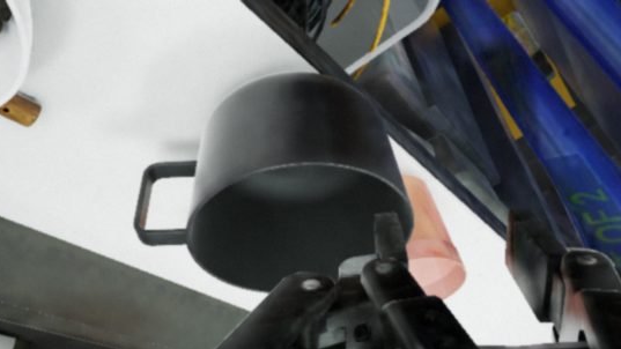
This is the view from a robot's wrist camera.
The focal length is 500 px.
Q1. The gripper should point straight at pixel (348, 78). How far must it move in each in-plane direction? Report lengths in centimeters.
A1. Left: 3.5 cm; up: 3.1 cm

Q2. Identify whether the black cup @ (316, 201) is left or right of the gripper in the image.
A2. Left

Q3. Which way should you move, and how far in each direction, so you point directly at pixel (150, 277)? Report lengths in centimeters.
A3. Left: 21.3 cm; down: 14.8 cm

Q4. Current distance from fingertips to pixel (57, 223)? Report lengths in centimeters.
A4. 32.7 cm

Q5. How far in the gripper's pointing direction does the black cup @ (316, 201) lie beyond the fingertips? Report lengths in centimeters.
A5. 18.7 cm

